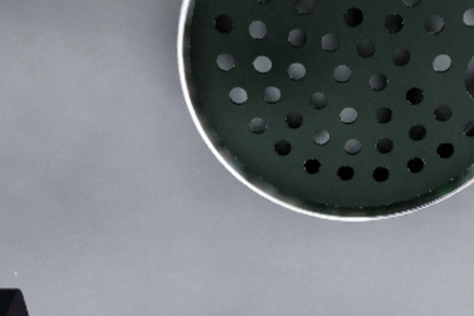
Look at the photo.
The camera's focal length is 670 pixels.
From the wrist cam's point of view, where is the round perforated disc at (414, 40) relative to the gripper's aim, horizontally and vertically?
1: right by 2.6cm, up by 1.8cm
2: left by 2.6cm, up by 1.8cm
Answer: 1
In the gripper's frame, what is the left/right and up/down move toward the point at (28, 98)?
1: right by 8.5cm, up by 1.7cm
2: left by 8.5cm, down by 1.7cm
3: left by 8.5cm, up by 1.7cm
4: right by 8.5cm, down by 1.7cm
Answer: 2
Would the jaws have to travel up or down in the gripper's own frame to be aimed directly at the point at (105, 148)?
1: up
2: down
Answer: 2
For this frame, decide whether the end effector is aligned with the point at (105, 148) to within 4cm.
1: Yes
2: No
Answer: 2
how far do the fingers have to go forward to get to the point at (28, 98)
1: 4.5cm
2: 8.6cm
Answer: 2
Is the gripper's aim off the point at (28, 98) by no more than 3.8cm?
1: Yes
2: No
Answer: 2
